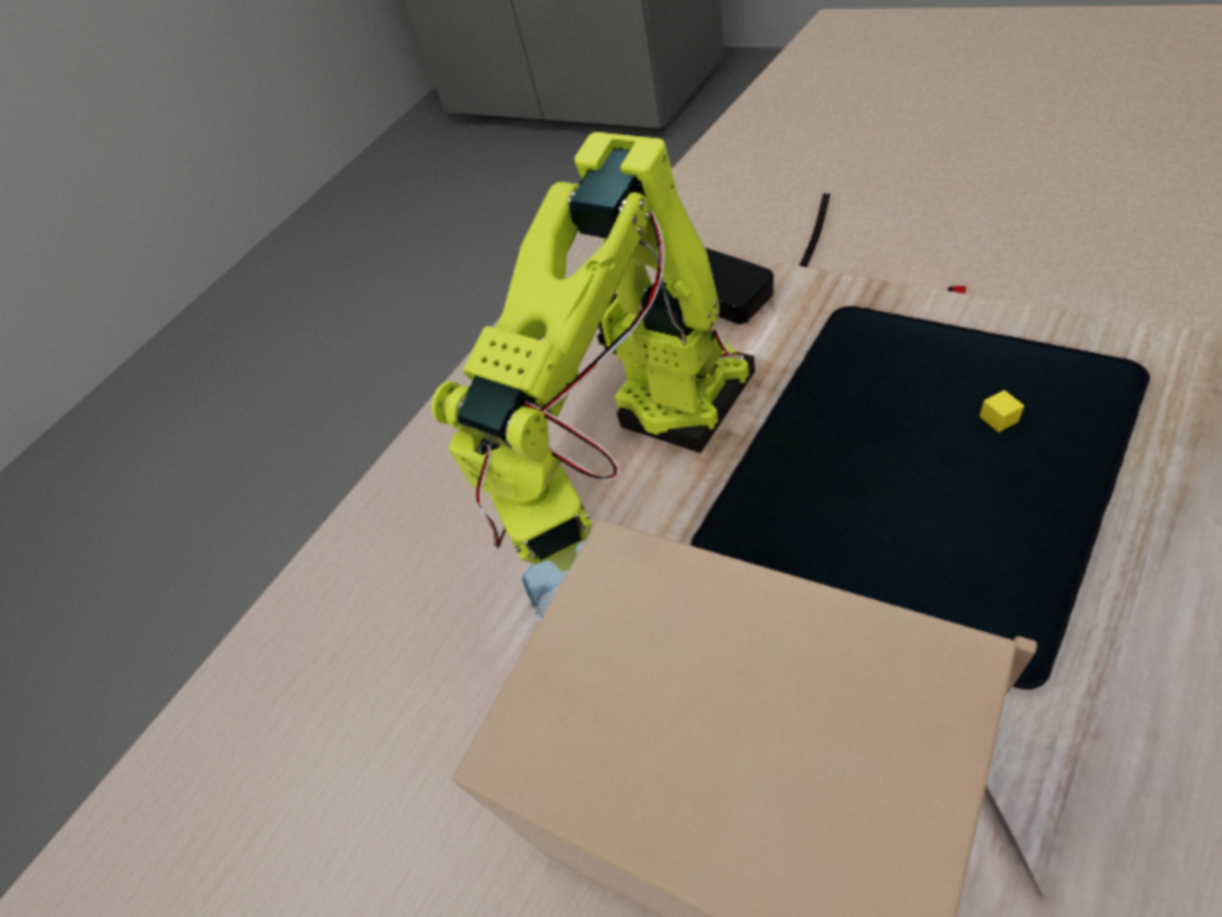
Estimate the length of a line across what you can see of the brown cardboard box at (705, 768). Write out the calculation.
Real size ≈ 20.0 cm
Opposite edges: (491, 708), (972, 843)
Size in pixels = √((972 - 491)² + (843 - 708)²) = 500 px
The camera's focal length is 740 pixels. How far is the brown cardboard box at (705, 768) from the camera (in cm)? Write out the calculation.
Distance = focal length · real size / size in pixels = 740 · 20.0 / 500 = 29.6 cm
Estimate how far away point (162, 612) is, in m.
1.653
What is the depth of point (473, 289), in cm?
209.5
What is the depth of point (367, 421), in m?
1.869
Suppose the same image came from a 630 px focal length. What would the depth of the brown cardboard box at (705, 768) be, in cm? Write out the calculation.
Distance = focal length · real size / size in pixels = 630 · 20.0 / 500 = 25.2 cm
